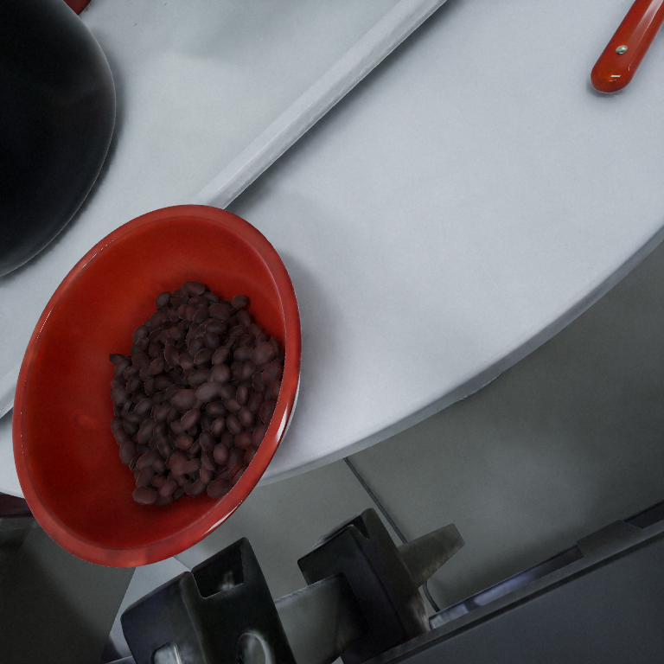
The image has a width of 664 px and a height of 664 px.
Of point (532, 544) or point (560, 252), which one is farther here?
point (532, 544)

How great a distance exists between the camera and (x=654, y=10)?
21.4cm

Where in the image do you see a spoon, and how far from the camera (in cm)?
(645, 26), 21.4 cm

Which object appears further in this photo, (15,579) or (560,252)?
(15,579)

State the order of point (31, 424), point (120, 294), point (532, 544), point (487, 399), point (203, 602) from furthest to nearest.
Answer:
1. point (487, 399)
2. point (532, 544)
3. point (120, 294)
4. point (31, 424)
5. point (203, 602)

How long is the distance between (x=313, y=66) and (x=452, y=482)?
797mm

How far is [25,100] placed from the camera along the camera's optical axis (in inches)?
11.35

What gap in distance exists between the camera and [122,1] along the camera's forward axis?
0.421 metres

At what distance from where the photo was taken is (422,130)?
0.854 feet

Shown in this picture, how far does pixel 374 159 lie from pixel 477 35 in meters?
0.087

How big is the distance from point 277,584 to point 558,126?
1005 mm

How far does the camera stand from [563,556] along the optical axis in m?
0.749

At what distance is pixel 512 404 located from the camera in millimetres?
910

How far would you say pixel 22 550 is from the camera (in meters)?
1.297

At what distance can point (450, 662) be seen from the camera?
10.2cm

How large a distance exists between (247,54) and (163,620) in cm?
34.8

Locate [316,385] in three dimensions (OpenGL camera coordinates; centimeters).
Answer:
(-0.8, -2.7, -24.1)

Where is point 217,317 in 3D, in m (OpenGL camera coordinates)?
(-0.061, 0.008, -0.257)
